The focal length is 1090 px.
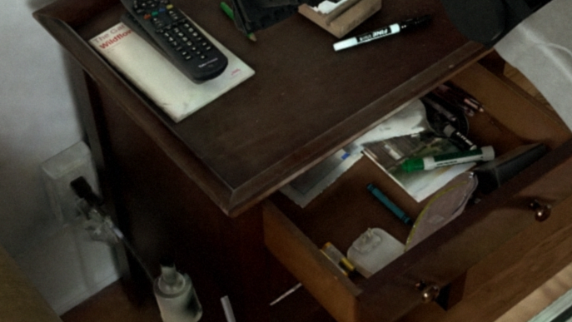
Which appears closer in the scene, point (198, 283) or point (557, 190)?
point (557, 190)

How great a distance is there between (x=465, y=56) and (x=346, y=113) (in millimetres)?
165

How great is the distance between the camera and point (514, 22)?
916 mm

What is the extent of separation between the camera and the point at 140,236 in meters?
1.685

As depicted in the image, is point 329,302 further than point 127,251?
No

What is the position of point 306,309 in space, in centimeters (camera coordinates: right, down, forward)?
(3.4, 24.1, 177.2)

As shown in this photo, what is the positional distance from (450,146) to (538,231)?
66.1cm

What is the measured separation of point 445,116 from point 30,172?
0.645 metres

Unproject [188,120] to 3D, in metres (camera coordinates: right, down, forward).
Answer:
(-0.119, -0.050, 1.323)

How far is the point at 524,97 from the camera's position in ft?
4.559

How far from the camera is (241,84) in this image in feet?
4.463

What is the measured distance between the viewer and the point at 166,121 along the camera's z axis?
1.323 meters

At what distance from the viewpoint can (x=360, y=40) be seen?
1.395 metres

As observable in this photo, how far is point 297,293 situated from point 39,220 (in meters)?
0.437

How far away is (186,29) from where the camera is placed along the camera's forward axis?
1349 millimetres

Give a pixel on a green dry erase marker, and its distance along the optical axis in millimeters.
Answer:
(464,155), 1397 millimeters

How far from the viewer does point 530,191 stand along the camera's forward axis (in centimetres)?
131.3

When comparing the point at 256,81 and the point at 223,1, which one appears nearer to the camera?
the point at 256,81
